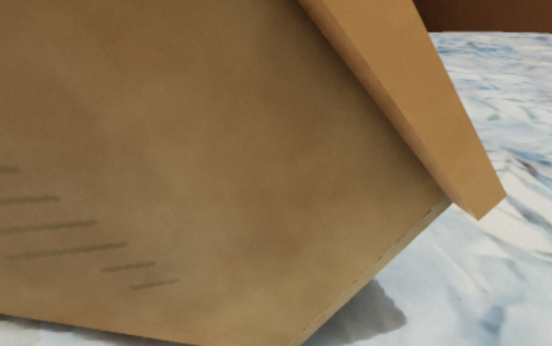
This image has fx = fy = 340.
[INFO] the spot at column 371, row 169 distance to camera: 3.2 inches
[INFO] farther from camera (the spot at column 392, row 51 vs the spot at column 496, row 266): The spot at column 496, row 266
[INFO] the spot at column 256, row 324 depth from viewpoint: 3.8 inches
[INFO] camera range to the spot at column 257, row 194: 2.9 inches
